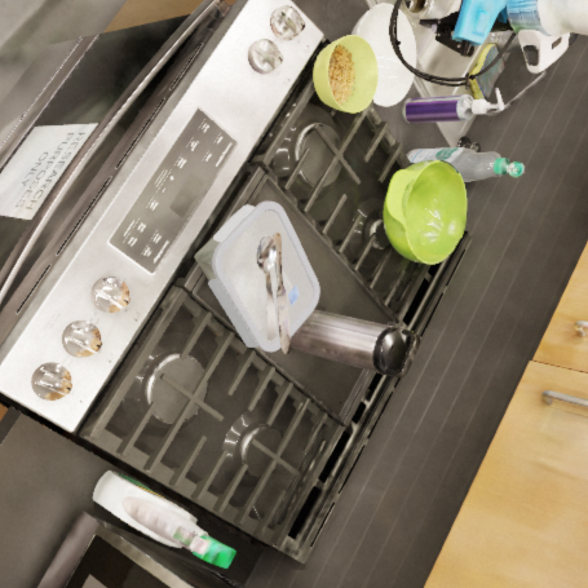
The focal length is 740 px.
Based on this photo, what's the distance between the stove grate located at (396, 154) and the small yellow green bowl located at (367, 80)?
A: 29 cm B: 83 cm C: 17 cm D: 49 cm
C
the spot at (29, 154) vs the spot at (556, 562), which is further away
A: the spot at (29, 154) B: the spot at (556, 562)
A
Find the distance between the small yellow green bowl located at (367, 80) and the camera.
A: 533 cm B: 1099 cm C: 126 cm D: 259 cm
C
Estimate the camera's range to the spot at (243, 71).
A: 181 cm B: 283 cm C: 116 cm
C
Which is farther out, the spot at (230, 555) or the stove grate located at (396, 154)?
A: the spot at (230, 555) B: the stove grate located at (396, 154)
B
How much depth separates the spot at (114, 544) from the spot at (518, 53)?
A: 39 cm B: 78 cm C: 19 cm D: 157 cm
B
Estimate how far from the lens the spot at (361, 383) is.
A: 141 cm B: 257 cm C: 858 cm D: 469 cm
A
